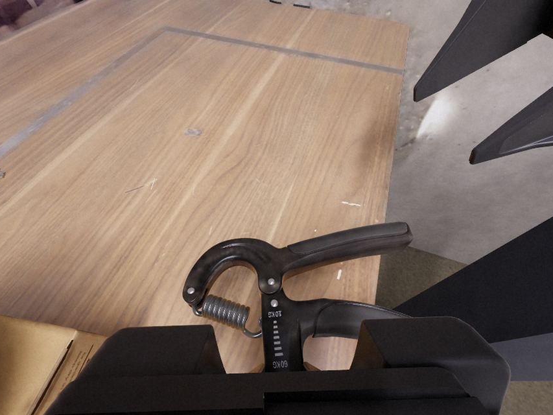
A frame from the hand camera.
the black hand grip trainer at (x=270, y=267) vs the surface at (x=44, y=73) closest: the black hand grip trainer at (x=270, y=267)
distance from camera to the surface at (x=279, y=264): 16.3 cm
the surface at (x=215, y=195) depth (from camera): 29.3 cm
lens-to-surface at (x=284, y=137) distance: 35.3 cm
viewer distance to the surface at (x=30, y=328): 13.3 cm
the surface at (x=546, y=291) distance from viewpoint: 32.1 cm
